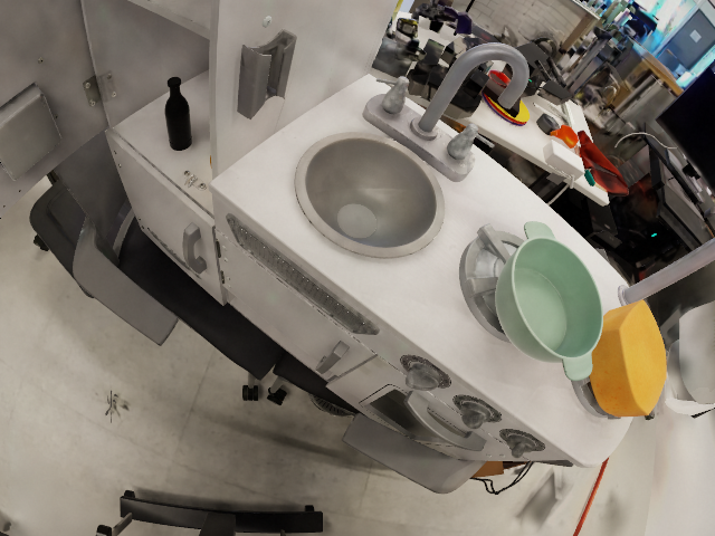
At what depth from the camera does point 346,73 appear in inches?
16.35

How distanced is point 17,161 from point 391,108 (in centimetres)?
46.7

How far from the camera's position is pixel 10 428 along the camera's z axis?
0.704m

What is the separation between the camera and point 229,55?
0.220 meters

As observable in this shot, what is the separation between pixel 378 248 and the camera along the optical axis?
338mm

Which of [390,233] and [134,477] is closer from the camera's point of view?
[390,233]

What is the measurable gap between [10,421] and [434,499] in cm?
148.8

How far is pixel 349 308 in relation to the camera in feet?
1.120

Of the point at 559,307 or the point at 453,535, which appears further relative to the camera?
the point at 453,535

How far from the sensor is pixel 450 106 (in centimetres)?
88.5

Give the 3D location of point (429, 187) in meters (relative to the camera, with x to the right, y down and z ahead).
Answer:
(0.082, -0.092, 0.398)

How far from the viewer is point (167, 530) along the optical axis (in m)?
0.775

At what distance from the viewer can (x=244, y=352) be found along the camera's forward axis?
0.674m

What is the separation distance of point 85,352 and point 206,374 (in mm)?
429

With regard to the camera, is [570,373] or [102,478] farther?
[102,478]

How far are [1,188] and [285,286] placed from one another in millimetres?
407

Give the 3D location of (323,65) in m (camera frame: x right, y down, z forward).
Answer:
(-0.037, -0.222, 0.351)
